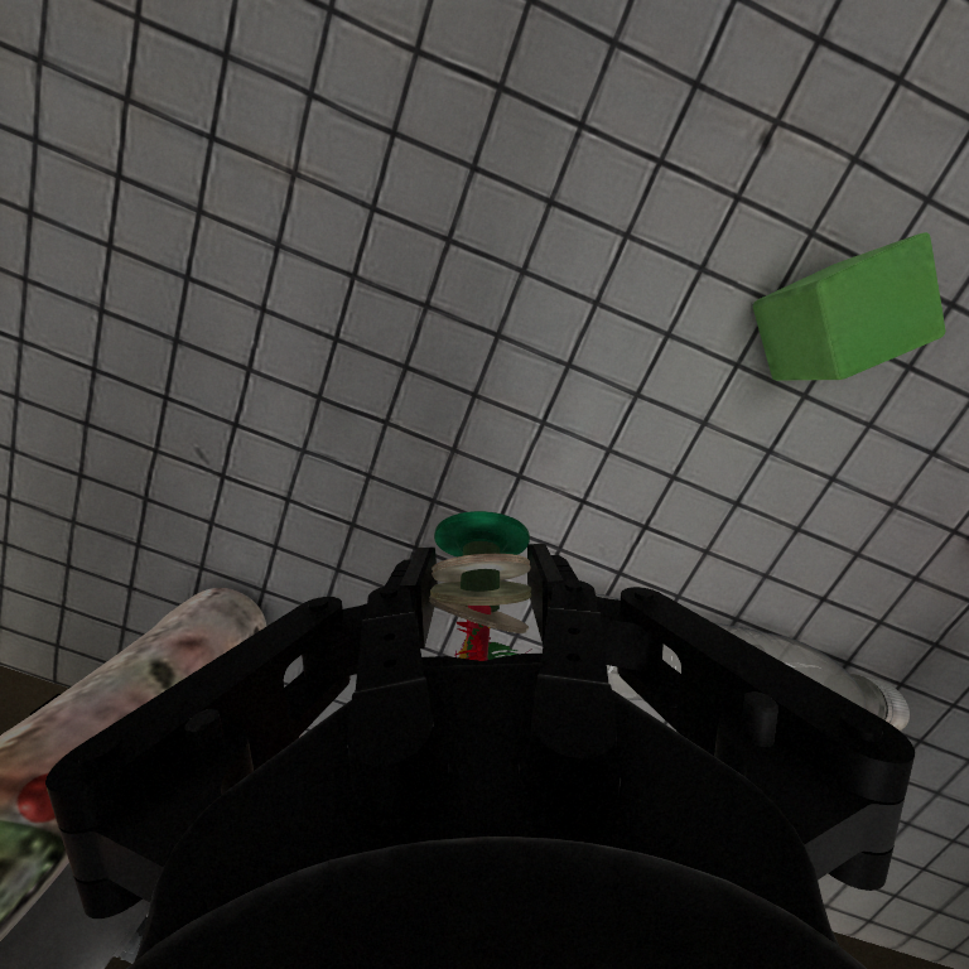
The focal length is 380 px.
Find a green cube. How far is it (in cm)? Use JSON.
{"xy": [828, 321], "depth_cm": 18.1}
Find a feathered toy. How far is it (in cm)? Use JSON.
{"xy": [477, 573], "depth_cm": 13.9}
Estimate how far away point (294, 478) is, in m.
0.261
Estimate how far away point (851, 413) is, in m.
0.238
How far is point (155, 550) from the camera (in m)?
0.278
